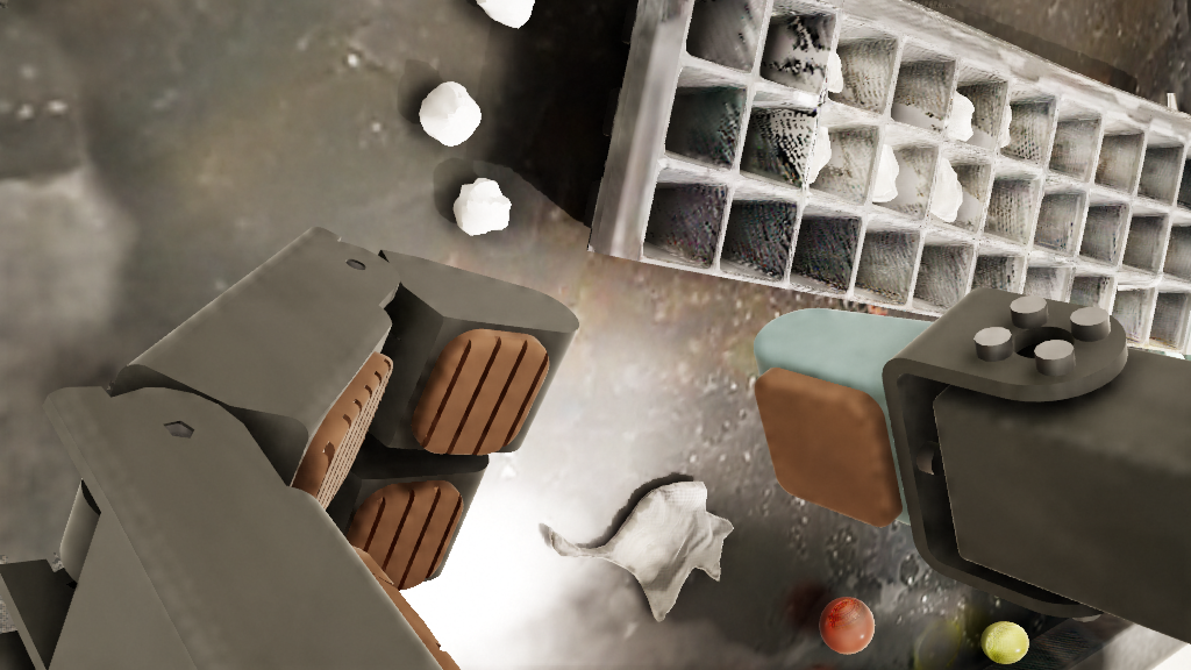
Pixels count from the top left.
### I'd like to know the width of the red cherry tomato at [851, 625]. Give it in cm. Roughly is fine. Use a full sentence.
The red cherry tomato at [851, 625] has a width of 2 cm.

### Which one is deeper in the image, the green cherry tomato at [997, 641] or the grey paper scrap at [698, 535]? Use a full sentence.
Of the grey paper scrap at [698, 535] and the green cherry tomato at [997, 641], the camera is farther from the green cherry tomato.

### Estimate depth: the red cherry tomato at [851, 625]. Give it in cm. Roughly is fine. Use a full sentence.
The red cherry tomato at [851, 625] lies at roughly 42 cm from the camera.

